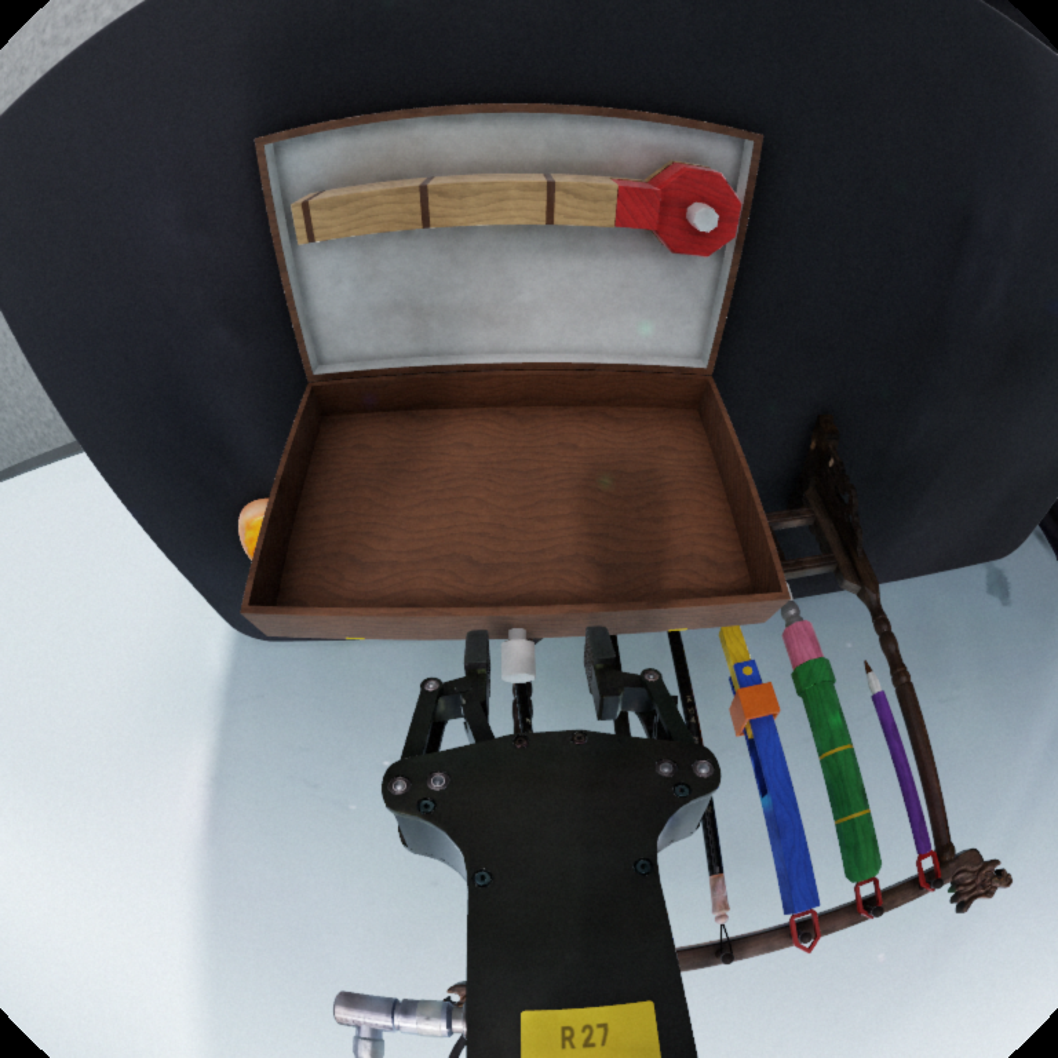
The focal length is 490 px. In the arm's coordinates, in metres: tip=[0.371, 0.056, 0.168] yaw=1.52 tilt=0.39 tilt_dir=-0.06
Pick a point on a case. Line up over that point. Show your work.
Case: at (542, 464)
Going straight down, the gripper lands at: (521, 385)
Error right in the image: about 0.010 m
Error up in the image: about -0.027 m
Image right, in the arm's axes = (cos(yaw), sin(yaw)) = (cos(1.52), sin(1.52)) = (0.051, 0.999)
Image up, in the arm's axes = (-sin(yaw), cos(yaw)) = (-0.999, 0.051)
Move = error right * image right + error up * image up = 0.010 * (0.051, 0.999) + (-0.027) * (-0.999, 0.051) = (0.027, 0.009) m
Goal = tip + move = (0.371, 0.056) + (0.027, 0.009) = (0.398, 0.065) m
Length of the move = sqrt(0.027^2 + 0.009^2) = 0.028 m
Lined up already (within 0.02 m)? 0.028 >= 0.02, so no
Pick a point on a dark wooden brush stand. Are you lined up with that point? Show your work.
Dark wooden brush stand: at (812, 500)
Going straight down, the gripper lands at: (521, 385)
Error right in the image: about 0.232 m
Error up in the image: about -0.083 m
Image right, in the arm's axes = (cos(yaw), sin(yaw)) = (cos(1.52), sin(1.52)) = (0.051, 0.999)
Image up, in the arm's axes = (-sin(yaw), cos(yaw)) = (-0.999, 0.051)
Move = error right * image right + error up * image up = 0.232 * (0.051, 0.999) + (-0.083) * (-0.999, 0.051) = (0.095, 0.228) m
Goal = tip + move = (0.371, 0.056) + (0.095, 0.228) = (0.466, 0.284) m
Length of the move = sqrt(0.095^2 + 0.228^2) = 0.247 m
Lined up (within 0.02 m)? 0.247 >= 0.02, so no
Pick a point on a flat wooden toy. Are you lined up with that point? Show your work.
Flat wooden toy: at (681, 207)
Going straight down, the gripper lands at: (521, 385)
Error right in the image: about 0.079 m
Error up in the image: about 0.119 m
Image right, in the arm's axes = (cos(yaw), sin(yaw)) = (cos(1.52), sin(1.52)) = (0.051, 0.999)
Image up, in the arm's axes = (-sin(yaw), cos(yaw)) = (-0.999, 0.051)
Move = error right * image right + error up * image up = 0.079 * (0.051, 0.999) + 0.119 * (-0.999, 0.051) = (-0.115, 0.085) m
Goal = tip + move = (0.371, 0.056) + (-0.115, 0.085) = (0.256, 0.141) m
Length of the move = sqrt((-0.115)^2 + 0.085^2) = 0.143 m
Lined up (within 0.02 m)? 0.143 >= 0.02, so no
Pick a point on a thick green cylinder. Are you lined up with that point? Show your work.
Thick green cylinder: at (820, 710)
Going straight down, the gripper lands at: (521, 385)
Error right in the image: about 0.163 m
Error up in the image: about -0.080 m
Image right, in the arm's axes = (cos(yaw), sin(yaw)) = (cos(1.52), sin(1.52)) = (0.051, 0.999)
Image up, in the arm's axes = (-sin(yaw), cos(yaw)) = (-0.999, 0.051)
Move = error right * image right + error up * image up = 0.163 * (0.051, 0.999) + (-0.080) * (-0.999, 0.051) = (0.088, 0.159) m
Goal = tip + move = (0.371, 0.056) + (0.088, 0.159) = (0.459, 0.215) m
Length of the move = sqrt(0.088^2 + 0.159^2) = 0.182 m
Lined up (within 0.02 m)? 0.182 >= 0.02, so no
